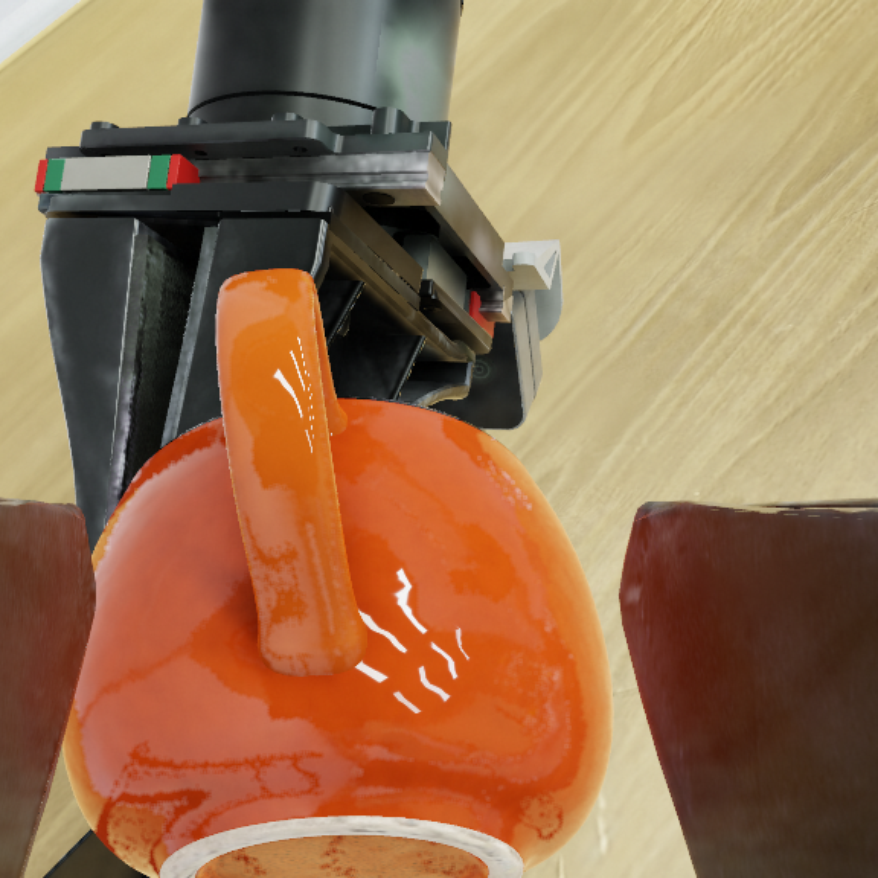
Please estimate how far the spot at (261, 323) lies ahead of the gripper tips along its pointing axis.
1.6 inches

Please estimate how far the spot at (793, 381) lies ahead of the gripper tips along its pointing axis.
11.0 inches

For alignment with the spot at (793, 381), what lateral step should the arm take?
6.7 inches right

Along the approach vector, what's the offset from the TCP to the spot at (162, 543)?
1.7 inches

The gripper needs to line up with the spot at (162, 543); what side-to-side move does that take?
1.0 inches left

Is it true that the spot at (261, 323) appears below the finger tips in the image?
no

